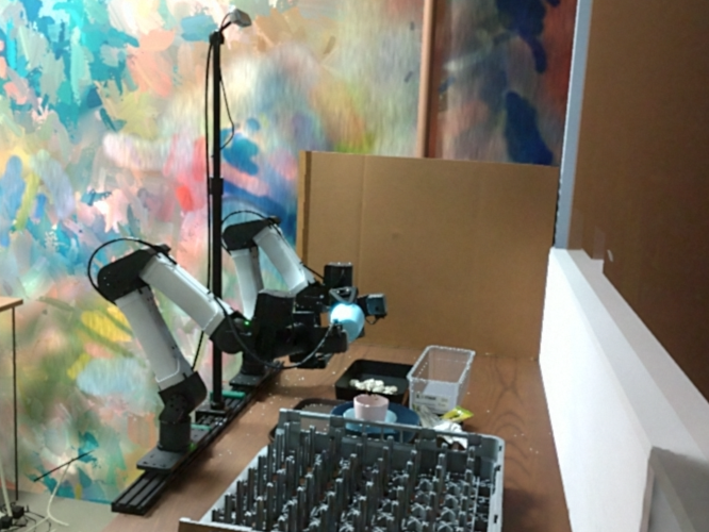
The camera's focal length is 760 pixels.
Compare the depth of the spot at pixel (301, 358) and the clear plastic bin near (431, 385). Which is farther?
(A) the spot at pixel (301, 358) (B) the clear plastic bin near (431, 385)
(B)

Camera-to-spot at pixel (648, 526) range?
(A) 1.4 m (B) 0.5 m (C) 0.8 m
(C)

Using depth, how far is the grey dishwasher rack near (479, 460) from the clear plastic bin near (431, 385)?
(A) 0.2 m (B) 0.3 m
(B)

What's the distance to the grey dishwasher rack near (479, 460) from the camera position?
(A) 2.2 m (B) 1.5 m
(B)

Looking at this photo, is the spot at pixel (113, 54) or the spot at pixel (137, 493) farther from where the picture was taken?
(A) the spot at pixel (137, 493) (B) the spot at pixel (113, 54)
(B)

